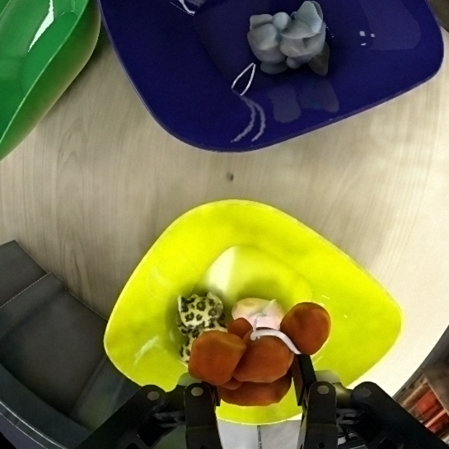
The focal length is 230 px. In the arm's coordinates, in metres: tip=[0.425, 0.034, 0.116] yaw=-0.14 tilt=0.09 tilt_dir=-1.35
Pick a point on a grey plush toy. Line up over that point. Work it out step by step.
Grey plush toy: at (305, 42)
Where the gripper would land: (253, 277)
Offset right in the picture ≈ 0.031 m
Offset up in the picture ≈ 0.183 m
Picture right, in the arm's axes = (cos(yaw), sin(yaw)) = (cos(-0.14), sin(-0.14)) = (0.990, -0.140)
Picture up, in the arm's axes = (-sin(yaw), cos(yaw)) = (0.140, 0.990)
Move = offset right × picture right + offset up × picture up = 0.031 × (0.990, -0.140) + 0.183 × (0.140, 0.990) = (0.056, 0.177) m
Goal = tip + move = (0.425, 0.034) + (0.056, 0.177) = (0.481, 0.211) m
Length of the move = √(0.056² + 0.177²) = 0.186 m
Lined up to begin with (within 0.02 m)? 0.186 ≥ 0.02, so no
